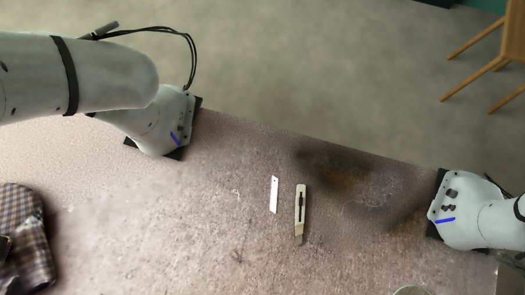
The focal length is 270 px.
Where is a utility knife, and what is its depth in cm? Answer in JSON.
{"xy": [299, 228], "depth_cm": 75.4}
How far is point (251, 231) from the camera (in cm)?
75.9
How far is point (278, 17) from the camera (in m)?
1.80
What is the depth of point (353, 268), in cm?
74.5
